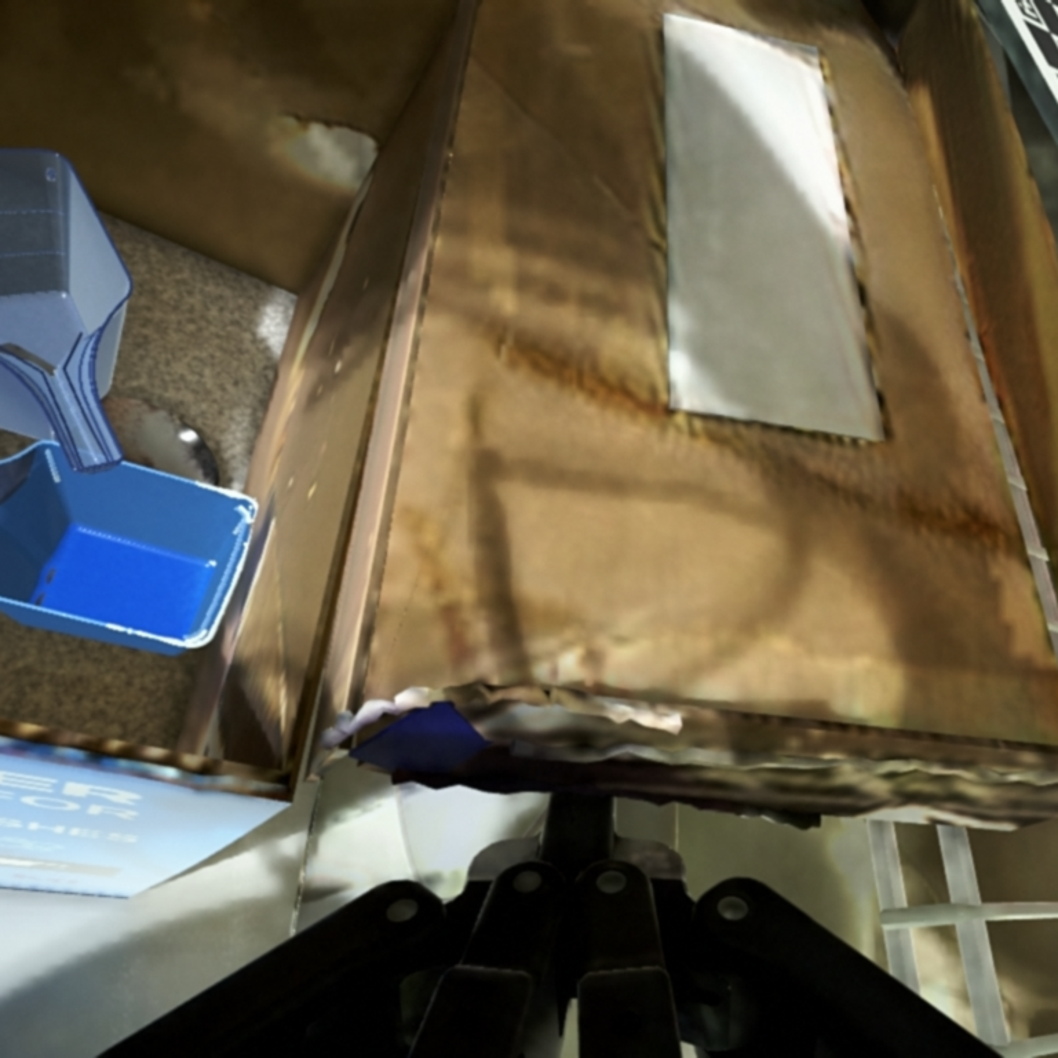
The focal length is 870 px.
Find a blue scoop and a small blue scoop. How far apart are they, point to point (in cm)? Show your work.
Blue scoop: pixel (3, 215), depth ≈ 32.2 cm
Small blue scoop: pixel (183, 548), depth ≈ 34.8 cm
Difference in the image plane ≈ 13.5 cm
Depth difference = 34.8 - 32.2 = 2.6 cm
Distance = √(difference in the image plane² + depth difference²) = √(13.5² + 2.6²) = 13.7 cm
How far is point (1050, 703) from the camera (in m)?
0.207
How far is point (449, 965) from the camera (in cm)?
12.6
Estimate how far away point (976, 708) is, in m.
0.197
